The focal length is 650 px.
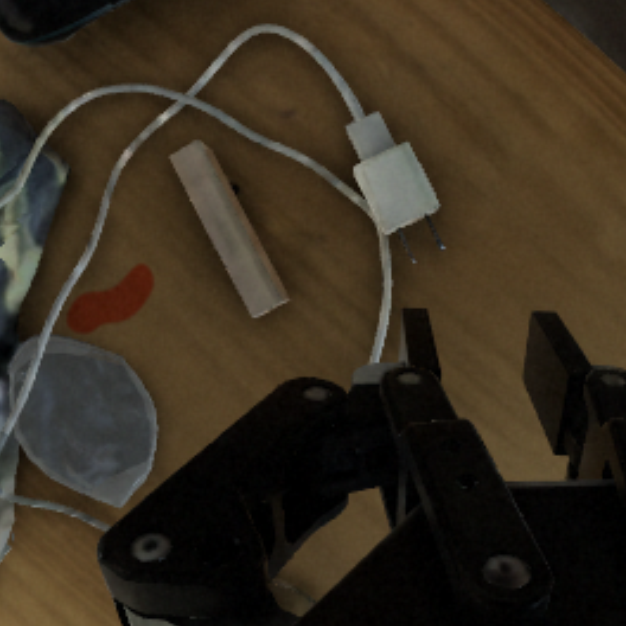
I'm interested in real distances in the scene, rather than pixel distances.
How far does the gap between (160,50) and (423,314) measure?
0.195 m

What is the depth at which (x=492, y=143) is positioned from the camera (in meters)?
0.266

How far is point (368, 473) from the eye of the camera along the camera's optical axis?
12.3 centimetres

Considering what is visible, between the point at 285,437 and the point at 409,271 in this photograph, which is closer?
the point at 285,437

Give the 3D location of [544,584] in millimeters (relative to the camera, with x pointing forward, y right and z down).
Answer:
(68, 27, 32)

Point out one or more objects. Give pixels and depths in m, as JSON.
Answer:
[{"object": "small translucent bag", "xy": [98, 456], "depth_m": 0.277}, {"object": "wooden block", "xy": [195, 157], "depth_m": 0.254}, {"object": "white charging cable", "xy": [371, 136], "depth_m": 0.249}]

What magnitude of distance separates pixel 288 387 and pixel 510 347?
0.173 m

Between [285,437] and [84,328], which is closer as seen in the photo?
[285,437]

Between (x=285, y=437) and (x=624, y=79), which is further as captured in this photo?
(x=624, y=79)

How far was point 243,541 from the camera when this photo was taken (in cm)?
8.3

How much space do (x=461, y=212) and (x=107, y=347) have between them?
16.8cm

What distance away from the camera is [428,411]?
0.112 meters

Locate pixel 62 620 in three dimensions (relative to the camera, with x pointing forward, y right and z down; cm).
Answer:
(29.8, -13.6, 15.8)

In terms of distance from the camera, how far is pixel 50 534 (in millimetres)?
295

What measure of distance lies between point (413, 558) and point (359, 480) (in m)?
0.042

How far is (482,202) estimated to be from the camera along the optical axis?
0.267 m

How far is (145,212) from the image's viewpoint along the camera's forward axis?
281 millimetres

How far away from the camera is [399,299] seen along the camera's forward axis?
0.895ft
